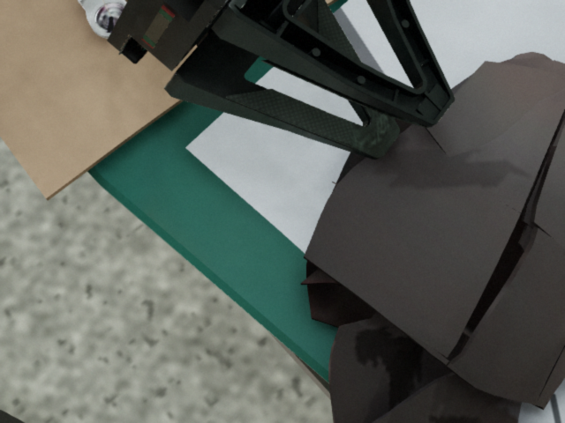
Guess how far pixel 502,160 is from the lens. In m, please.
0.402m.
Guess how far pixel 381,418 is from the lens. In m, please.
0.397m.
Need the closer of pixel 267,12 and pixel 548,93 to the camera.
Pixel 267,12.
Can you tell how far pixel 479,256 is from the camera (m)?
0.389m.
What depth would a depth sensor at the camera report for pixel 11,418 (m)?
0.829m.
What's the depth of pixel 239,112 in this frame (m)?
0.396m.
